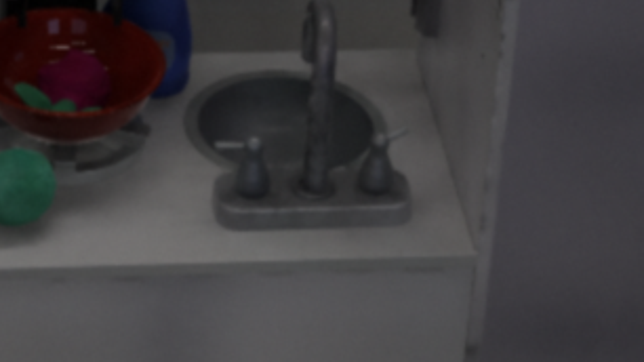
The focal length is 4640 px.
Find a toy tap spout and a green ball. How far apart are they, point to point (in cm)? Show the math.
Toy tap spout: pixel (314, 22), depth ≈ 363.6 cm
Green ball: pixel (22, 184), depth ≈ 363.2 cm
Difference across the image ≈ 26.2 cm
Depth difference = 363.6 - 363.2 = 0.4 cm
Distance = √(difference across the image² + depth difference²) = √(26.2² + 0.4²) = 26.2 cm
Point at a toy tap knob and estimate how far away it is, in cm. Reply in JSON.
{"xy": [253, 161], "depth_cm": 366.4}
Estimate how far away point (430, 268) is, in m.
3.668
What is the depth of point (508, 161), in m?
3.608
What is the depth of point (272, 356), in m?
3.703
